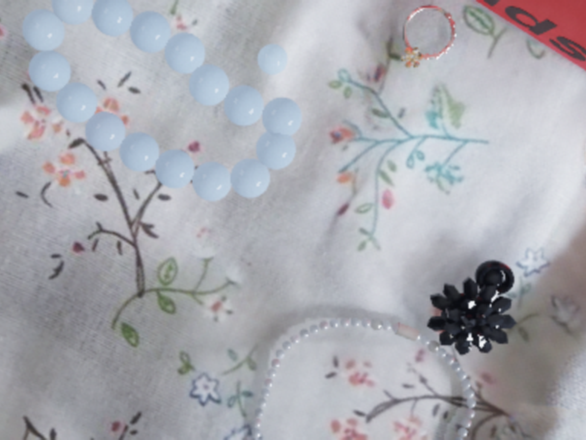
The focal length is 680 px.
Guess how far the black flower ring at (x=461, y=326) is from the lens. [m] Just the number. 0.193
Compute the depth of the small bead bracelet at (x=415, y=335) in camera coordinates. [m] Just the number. 0.199
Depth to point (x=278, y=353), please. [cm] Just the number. 19.7
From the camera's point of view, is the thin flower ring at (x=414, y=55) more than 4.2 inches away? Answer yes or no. Yes.
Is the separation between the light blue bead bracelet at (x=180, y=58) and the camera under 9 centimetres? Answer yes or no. No.
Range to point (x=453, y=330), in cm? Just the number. 19.4
